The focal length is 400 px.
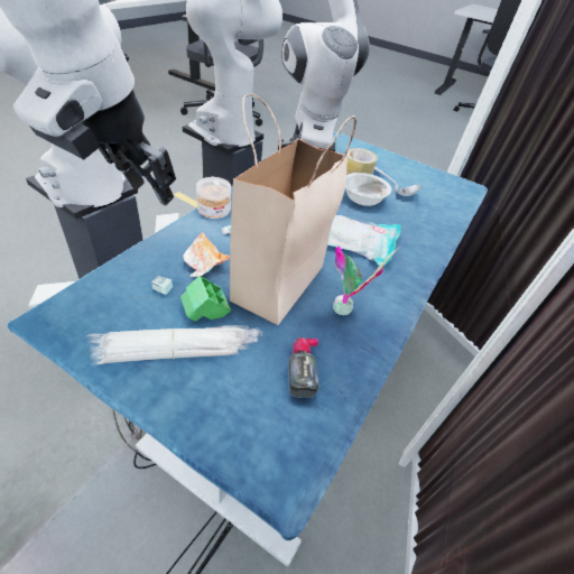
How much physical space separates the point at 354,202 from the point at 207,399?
0.703 metres

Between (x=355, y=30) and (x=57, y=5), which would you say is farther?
(x=355, y=30)

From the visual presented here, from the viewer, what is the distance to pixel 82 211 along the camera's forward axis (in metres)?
0.912

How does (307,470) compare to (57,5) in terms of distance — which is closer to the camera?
(57,5)

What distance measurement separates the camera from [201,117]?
1224mm

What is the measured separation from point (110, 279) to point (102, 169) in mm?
288

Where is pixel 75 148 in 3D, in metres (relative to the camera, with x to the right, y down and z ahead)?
(-0.229, -0.150, 0.431)

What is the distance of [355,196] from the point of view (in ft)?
3.491

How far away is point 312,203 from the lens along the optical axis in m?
0.637

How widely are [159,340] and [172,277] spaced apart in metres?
0.196

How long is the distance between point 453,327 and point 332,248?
925mm

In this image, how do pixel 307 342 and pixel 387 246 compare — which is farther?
pixel 387 246

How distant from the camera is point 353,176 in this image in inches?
44.43

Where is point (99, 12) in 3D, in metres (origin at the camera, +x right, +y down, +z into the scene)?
(-0.188, -0.275, 0.399)

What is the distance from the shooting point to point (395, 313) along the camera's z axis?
0.811 metres

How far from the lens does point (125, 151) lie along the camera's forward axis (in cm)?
51.4

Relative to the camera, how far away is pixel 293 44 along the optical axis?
75.6 cm

